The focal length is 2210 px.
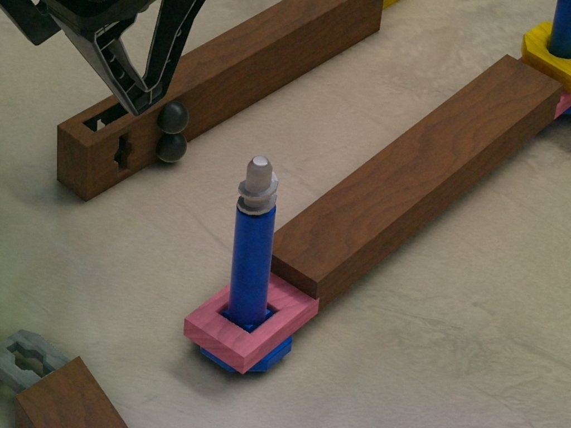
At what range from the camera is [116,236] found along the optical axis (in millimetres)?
772

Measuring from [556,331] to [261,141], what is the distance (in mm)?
136

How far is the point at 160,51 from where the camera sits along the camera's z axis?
0.726 meters

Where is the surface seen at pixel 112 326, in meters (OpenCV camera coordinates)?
(-0.058, 0.038, 0.739)

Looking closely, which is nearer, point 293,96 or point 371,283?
point 371,283

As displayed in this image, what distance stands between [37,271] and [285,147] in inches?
4.39

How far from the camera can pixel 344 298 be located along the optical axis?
0.757 meters

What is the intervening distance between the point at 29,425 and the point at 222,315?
0.078 meters

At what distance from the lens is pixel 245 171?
802 millimetres

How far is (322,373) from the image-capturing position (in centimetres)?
73.1

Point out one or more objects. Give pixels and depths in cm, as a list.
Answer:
- bolt (241, 307): 71.7 cm
- rail (334, 239): 74.3 cm

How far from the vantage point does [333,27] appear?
0.842 m

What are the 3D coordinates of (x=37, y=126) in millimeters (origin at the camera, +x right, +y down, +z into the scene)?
(-91, -32, 811)

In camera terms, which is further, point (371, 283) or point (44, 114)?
point (44, 114)

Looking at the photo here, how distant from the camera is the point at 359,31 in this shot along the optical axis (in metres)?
0.858

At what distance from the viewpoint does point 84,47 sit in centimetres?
68.3

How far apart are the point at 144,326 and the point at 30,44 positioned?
156mm

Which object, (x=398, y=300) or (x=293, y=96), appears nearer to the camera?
(x=398, y=300)
